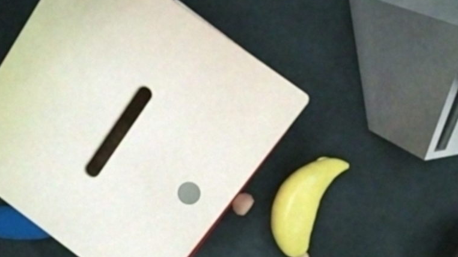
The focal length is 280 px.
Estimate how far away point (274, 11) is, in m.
0.229
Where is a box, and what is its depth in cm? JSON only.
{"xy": [65, 140], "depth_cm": 15.9}
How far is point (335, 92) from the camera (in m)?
0.233
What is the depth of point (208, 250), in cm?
25.1
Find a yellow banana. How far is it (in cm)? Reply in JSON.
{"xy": [297, 229], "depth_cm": 21.7}
